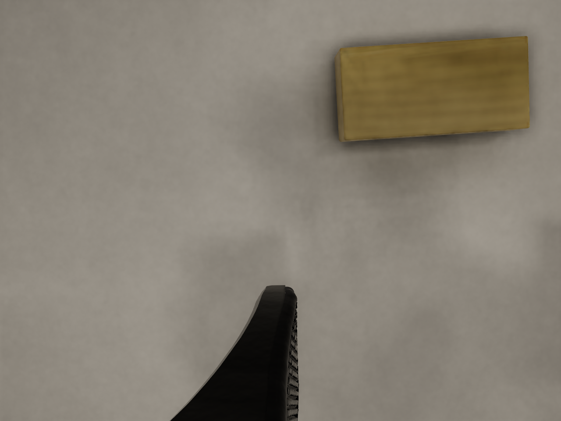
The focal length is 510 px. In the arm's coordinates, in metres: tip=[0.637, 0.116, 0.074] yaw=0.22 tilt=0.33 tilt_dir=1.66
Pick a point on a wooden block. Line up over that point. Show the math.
Wooden block: pixel (445, 96)
Spot straight below the gripper: (411, 255)
Gap right in the picture ≈ 0.008 m
Gap up in the picture ≈ 0.053 m
Picture right, in the arm's axes = (cos(yaw), sin(yaw)) = (cos(0.22), sin(0.22)) = (0.976, 0.218)
Picture up, in the arm's axes = (-sin(yaw), cos(yaw)) = (-0.218, 0.976)
Move = gap right × picture right + gap up × picture up = 0.008 × (0.976, 0.218) + 0.053 × (-0.218, 0.976) = (-0.004, 0.053) m
New position = tip + move = (0.637, 0.116) + (-0.004, 0.053) = (0.633, 0.169) m
Distance to move = √((-0.004)² + 0.053²) = 0.053 m
Lined up to begin with (within 0.02 m)? 0.053 ≥ 0.02, so no
